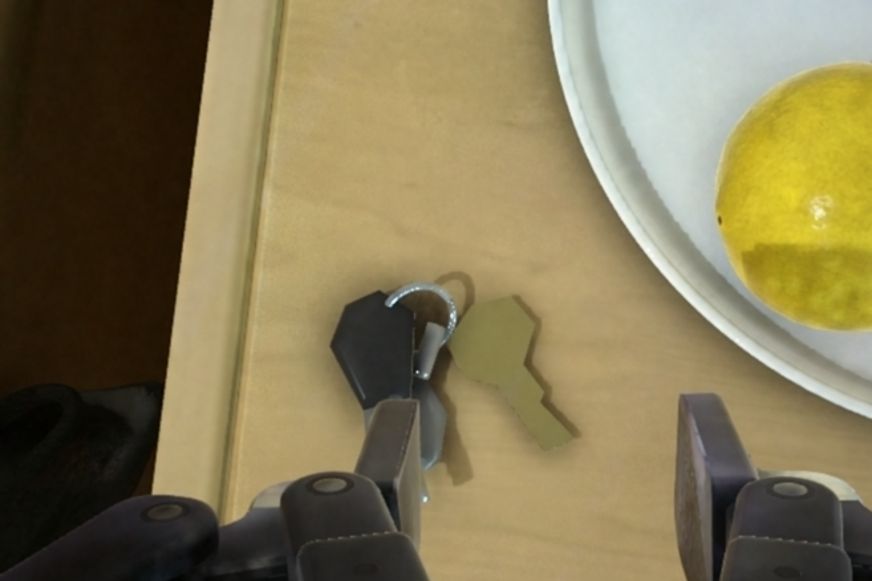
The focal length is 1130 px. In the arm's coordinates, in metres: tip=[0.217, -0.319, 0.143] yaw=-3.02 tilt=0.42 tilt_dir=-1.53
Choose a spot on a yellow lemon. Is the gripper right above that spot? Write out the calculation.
Yellow lemon: pixel (844, 206)
Going straight down, the gripper lands at: (513, 479)
Error right in the image ≈ 0.074 m
Error up in the image ≈ 0.062 m
Image right, in the arm's axes = (cos(yaw), sin(yaw)) = (cos(-3.02), sin(-3.02)) = (-0.993, -0.121)
Image up, in the arm's axes = (-sin(yaw), cos(yaw)) = (0.121, -0.993)
Move = error right × image right + error up × image up = 0.074 × (-0.993, -0.121) + 0.062 × (0.121, -0.993) = (-0.066, -0.071) m
Goal = tip + move = (0.217, -0.319) + (-0.066, -0.071) = (0.151, -0.390) m
Length of the move = √((-0.066)² + (-0.071)²) = 0.097 m
Lined up (within 0.02 m)? 0.097 ≥ 0.02, so no
